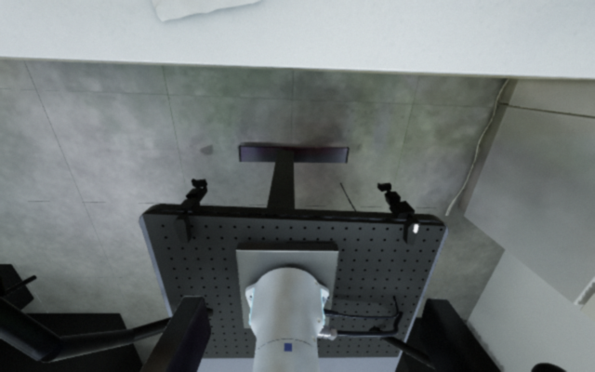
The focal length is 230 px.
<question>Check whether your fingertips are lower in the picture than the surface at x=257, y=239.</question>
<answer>yep</answer>
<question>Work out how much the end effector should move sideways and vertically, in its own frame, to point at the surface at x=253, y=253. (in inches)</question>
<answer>left: 4.0 inches, down: 9.3 inches</answer>
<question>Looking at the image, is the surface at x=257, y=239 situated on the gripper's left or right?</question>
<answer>left</answer>
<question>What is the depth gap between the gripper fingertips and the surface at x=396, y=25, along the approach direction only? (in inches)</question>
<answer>roughly 9.8 inches</answer>
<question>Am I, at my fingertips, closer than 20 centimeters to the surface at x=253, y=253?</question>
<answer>nope</answer>
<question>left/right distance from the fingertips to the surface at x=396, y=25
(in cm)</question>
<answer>right: 11.1 centimeters</answer>
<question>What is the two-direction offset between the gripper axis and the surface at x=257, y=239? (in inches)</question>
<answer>left: 3.8 inches, down: 8.7 inches</answer>
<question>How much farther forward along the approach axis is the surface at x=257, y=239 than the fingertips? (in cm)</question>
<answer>roughly 34.2 centimeters</answer>
